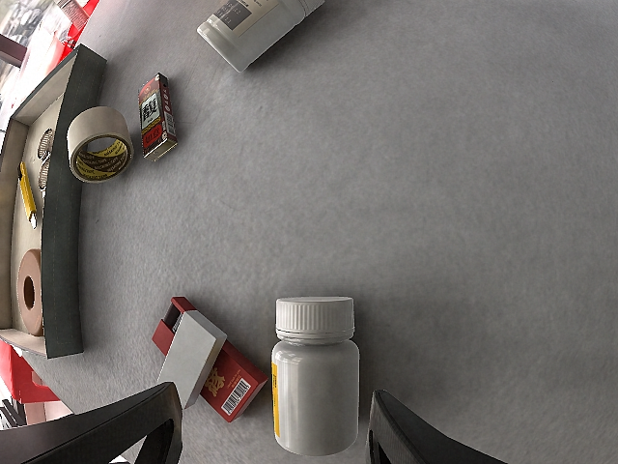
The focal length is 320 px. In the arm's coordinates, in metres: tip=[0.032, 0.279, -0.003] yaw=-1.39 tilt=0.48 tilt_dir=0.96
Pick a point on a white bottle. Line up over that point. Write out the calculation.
White bottle: at (304, 415)
Spot straight below the gripper: (300, 383)
Offset right in the picture: about 0.002 m
Offset up in the picture: about -0.013 m
Picture right, in the arm's axes = (cos(yaw), sin(yaw)) = (cos(-1.39), sin(-1.39)) = (0.180, -0.984)
Picture up, in the arm's axes = (-sin(yaw), cos(yaw)) = (0.984, 0.180)
Move = offset right * picture right + offset up * picture up = 0.002 * (0.180, -0.984) + (-0.013) * (0.984, 0.180) = (-0.012, -0.004) m
Goal = tip + move = (0.032, 0.279) + (-0.012, -0.004) = (0.020, 0.275) m
Distance to move = sqrt((-0.012)^2 + (-0.004)^2) = 0.013 m
Lined up before the move (within 0.02 m)? 0.013 < 0.02, so yes
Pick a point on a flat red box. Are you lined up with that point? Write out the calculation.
Flat red box: at (233, 372)
Spot straight below the gripper: (300, 383)
Offset right in the picture: about -0.047 m
Offset up in the picture: about -0.010 m (as if seen from straight overhead; perspective puts the point's pixel above the landing spot)
Picture right, in the arm's axes = (cos(yaw), sin(yaw)) = (cos(-1.39), sin(-1.39)) = (0.180, -0.984)
Picture up, in the arm's axes = (-sin(yaw), cos(yaw)) = (0.984, 0.180)
Move = offset right * picture right + offset up * picture up = -0.047 * (0.180, -0.984) + (-0.010) * (0.984, 0.180) = (-0.018, 0.044) m
Goal = tip + move = (0.032, 0.279) + (-0.018, 0.044) = (0.014, 0.323) m
Distance to move = sqrt((-0.018)^2 + 0.044^2) = 0.048 m
Lined up (within 0.02 m)? 0.048 >= 0.02, so no
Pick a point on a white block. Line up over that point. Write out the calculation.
White block: at (194, 370)
Spot straight below the gripper: (300, 383)
Offset right in the picture: about -0.063 m
Offset up in the picture: about -0.009 m (as if seen from straight overhead; perspective puts the point's pixel above the landing spot)
Picture right, in the arm's axes = (cos(yaw), sin(yaw)) = (cos(-1.39), sin(-1.39)) = (0.180, -0.984)
Picture up, in the arm's axes = (-sin(yaw), cos(yaw)) = (0.984, 0.180)
Move = offset right * picture right + offset up * picture up = -0.063 * (0.180, -0.984) + (-0.009) * (0.984, 0.180) = (-0.020, 0.060) m
Goal = tip + move = (0.032, 0.279) + (-0.020, 0.060) = (0.012, 0.339) m
Distance to move = sqrt((-0.020)^2 + 0.060^2) = 0.063 m
Lined up before the move (within 0.02 m)? 0.063 >= 0.02, so no
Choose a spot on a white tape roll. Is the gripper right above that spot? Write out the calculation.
White tape roll: at (119, 157)
Spot straight below the gripper: (300, 383)
Offset right in the picture: about -0.164 m
Offset up in the picture: about 0.126 m
Picture right, in the arm's axes = (cos(yaw), sin(yaw)) = (cos(-1.39), sin(-1.39)) = (0.180, -0.984)
Picture up, in the arm's axes = (-sin(yaw), cos(yaw)) = (0.984, 0.180)
Move = offset right * picture right + offset up * picture up = -0.164 * (0.180, -0.984) + 0.126 * (0.984, 0.180) = (0.094, 0.184) m
Goal = tip + move = (0.032, 0.279) + (0.094, 0.184) = (0.126, 0.463) m
Distance to move = sqrt(0.094^2 + 0.184^2) = 0.207 m
Lined up (within 0.02 m)? 0.207 >= 0.02, so no
